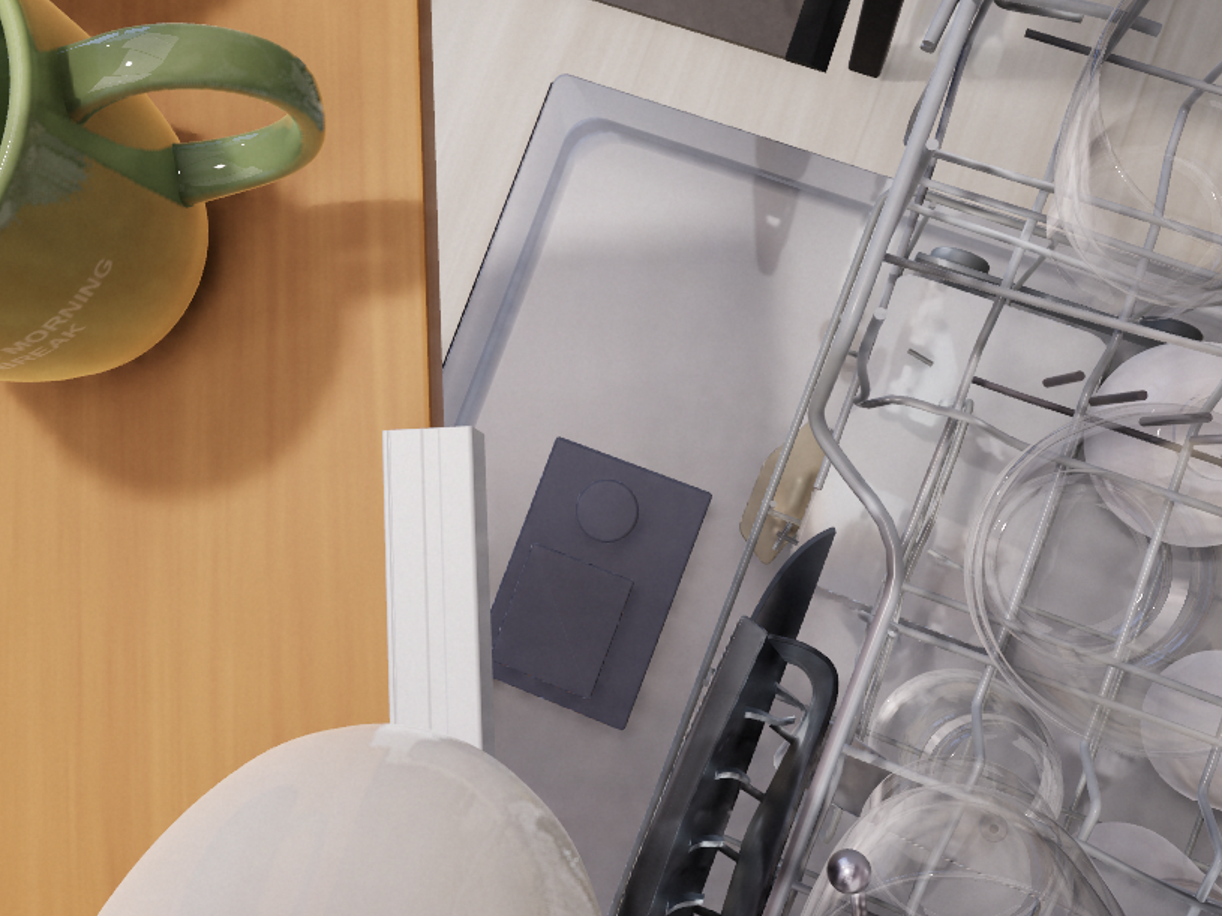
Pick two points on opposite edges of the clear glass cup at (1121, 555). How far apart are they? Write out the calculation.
Actual span ≈ 9.4 cm
Edges: (1121, 406), (1121, 752)
Apparent span = 752 - 406 = 346 px
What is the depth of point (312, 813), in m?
0.161
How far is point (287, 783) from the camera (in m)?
0.171
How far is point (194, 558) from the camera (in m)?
0.338
